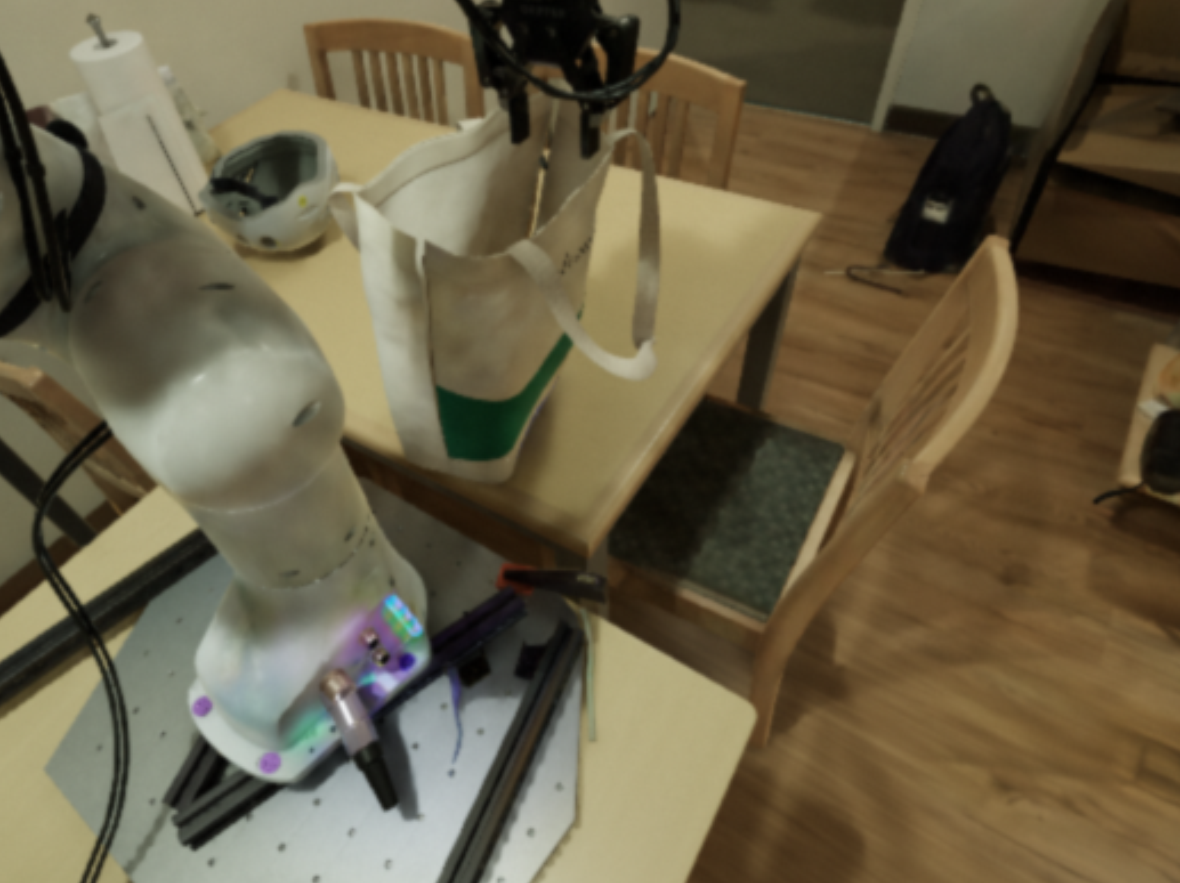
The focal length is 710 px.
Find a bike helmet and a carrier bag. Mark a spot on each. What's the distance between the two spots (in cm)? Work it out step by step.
Bike helmet: pixel (300, 167), depth ≈ 128.9 cm
Carrier bag: pixel (455, 211), depth ≈ 79.3 cm
Gap in the image plane ≈ 42.1 cm
Depth gap = 128.9 - 79.3 = 49.6 cm
Distance = √(gap in the image plane² + depth gap²) = √(42.1² + 49.6²) = 65.1 cm
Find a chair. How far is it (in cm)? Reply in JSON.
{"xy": [416, 37], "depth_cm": 160.7}
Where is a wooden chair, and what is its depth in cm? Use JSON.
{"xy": [715, 491], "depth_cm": 123.2}
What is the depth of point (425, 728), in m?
0.61
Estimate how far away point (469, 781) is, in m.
0.58
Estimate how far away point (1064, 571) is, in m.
1.56
